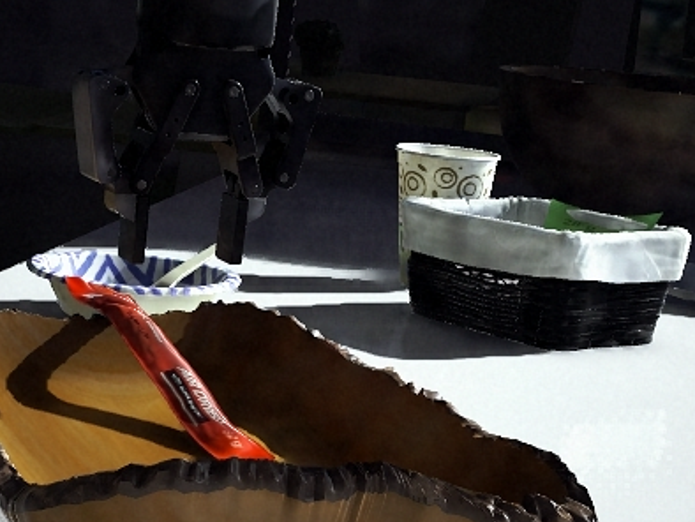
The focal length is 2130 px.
Say the depth of the black basket @ 475,281.
a. 0.16 metres
b. 0.34 metres
c. 1.60 metres
d. 0.74 metres
c
I'd like the distance from the camera to the large bowl @ 688,166.
a. 3.71 metres
b. 2.32 metres
b
What depth does the camera see the surface at 311,99 at?
a. 4.13 metres
b. 1.79 metres
c. 1.18 metres
d. 2.72 metres
c
I need to know: is the red stick packet @ 201,410 over 0.76 metres from the camera?
a. No
b. Yes
b
At what distance from the camera does the surface at 52,300 appear?
a. 1.57 metres
b. 0.95 metres
a
Is the camera more than 0.72 metres away from the surface at 112,311?
a. Yes
b. No
a
distance camera the surface at 528,406
a. 2.93 metres
b. 2.00 metres
c. 0.93 metres
d. 1.37 metres
d
